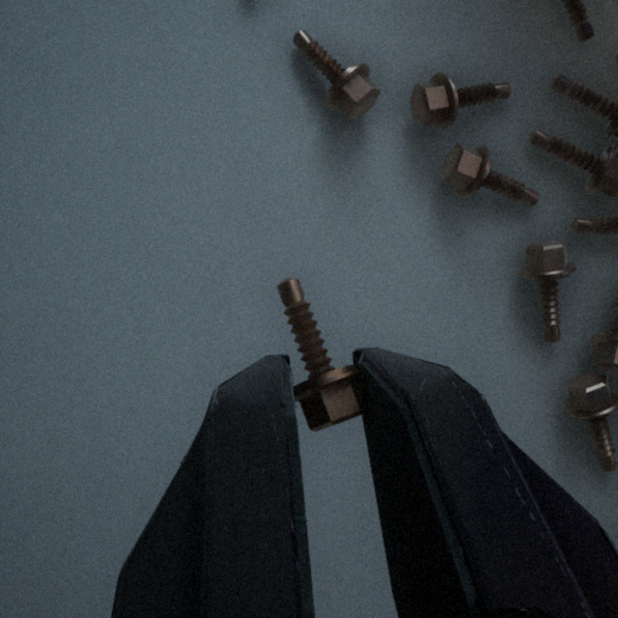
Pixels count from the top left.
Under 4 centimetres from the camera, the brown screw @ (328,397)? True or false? False.
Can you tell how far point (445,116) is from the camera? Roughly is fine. ~14 centimetres.
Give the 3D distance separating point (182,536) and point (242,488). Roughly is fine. ~1 centimetre.
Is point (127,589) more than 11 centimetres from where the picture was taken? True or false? False.
